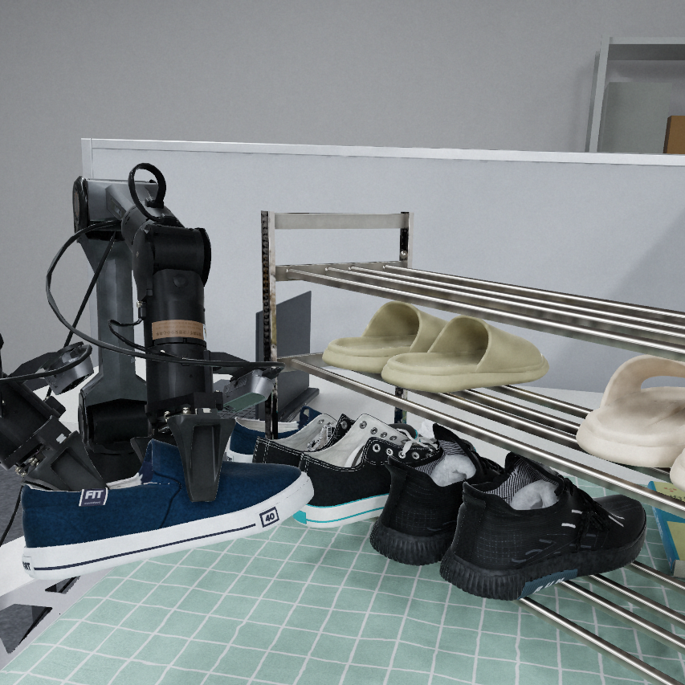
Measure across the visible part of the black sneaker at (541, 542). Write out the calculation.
True size ≈ 12.6 cm
Endpoints: (520, 599), (567, 477)
Apparent size = √((567 - 520)² + (599 - 477)²) = 131 px
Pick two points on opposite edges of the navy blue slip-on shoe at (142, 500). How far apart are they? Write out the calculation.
True size ≈ 24.4 cm
Endpoints: (22, 529), (293, 465)
Apparent size = √((293 - 22)² + (529 - 465)²) = 278 px
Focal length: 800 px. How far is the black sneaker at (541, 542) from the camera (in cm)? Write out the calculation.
Distance = focal length · true size / apparent size = 800 · 12.6 / 131 = 76.9 cm
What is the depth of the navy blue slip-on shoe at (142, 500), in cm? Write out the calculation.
Distance = focal length · true size / apparent size = 800 · 24.4 / 278 = 70.2 cm
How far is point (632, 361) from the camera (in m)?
0.740
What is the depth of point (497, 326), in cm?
191.8
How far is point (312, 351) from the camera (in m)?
2.040
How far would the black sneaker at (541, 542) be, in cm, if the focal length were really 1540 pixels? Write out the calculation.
Distance = focal length · true size / apparent size = 1540 · 12.6 / 131 = 148.1 cm
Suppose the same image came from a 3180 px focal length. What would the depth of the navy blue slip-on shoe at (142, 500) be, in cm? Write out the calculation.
Distance = focal length · true size / apparent size = 3180 · 24.4 / 278 = 279.1 cm
